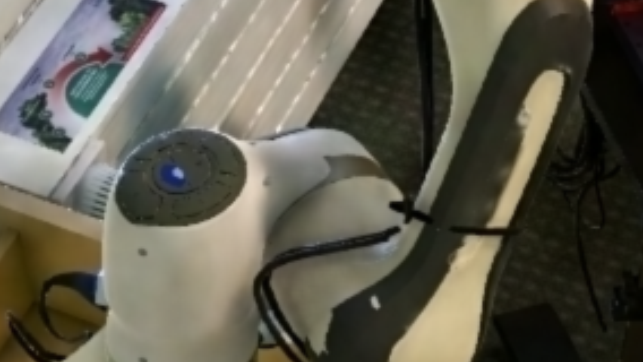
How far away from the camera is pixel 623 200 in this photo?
2.45 m

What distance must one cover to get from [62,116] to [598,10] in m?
0.48

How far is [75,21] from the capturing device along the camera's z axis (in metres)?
1.79

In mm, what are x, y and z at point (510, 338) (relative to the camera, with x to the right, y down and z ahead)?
(220, 183, 2218)

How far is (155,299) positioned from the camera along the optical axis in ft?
3.38

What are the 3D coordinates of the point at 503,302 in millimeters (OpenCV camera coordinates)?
(224, 149, 2346)

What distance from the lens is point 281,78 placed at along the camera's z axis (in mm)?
2155

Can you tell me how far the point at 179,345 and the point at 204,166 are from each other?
4.12 inches

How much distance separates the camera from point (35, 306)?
65.05 inches

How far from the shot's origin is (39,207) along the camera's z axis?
5.145 ft

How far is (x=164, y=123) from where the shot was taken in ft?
6.08

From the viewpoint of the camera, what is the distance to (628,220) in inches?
95.70

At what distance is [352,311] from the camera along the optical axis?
39.88 inches

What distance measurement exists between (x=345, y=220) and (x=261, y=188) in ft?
0.16

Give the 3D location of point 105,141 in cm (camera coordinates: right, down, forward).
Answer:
(-19.4, -3.5, 173.4)

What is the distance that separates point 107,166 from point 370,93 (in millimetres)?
894

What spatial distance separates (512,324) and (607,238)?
243 mm
